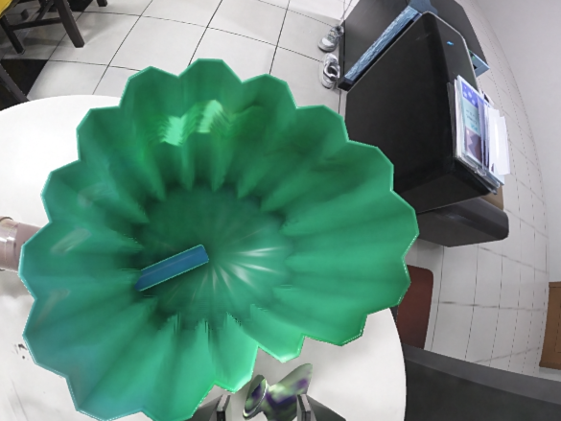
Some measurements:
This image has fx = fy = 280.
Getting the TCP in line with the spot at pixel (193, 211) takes 4.7 cm to the left and 12.4 cm up.
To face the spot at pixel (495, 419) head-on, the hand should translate 34.3 cm to the right and 16.4 cm down.
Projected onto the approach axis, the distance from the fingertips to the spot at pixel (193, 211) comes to 2.0 cm.
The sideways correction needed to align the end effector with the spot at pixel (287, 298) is 1.4 cm to the right.
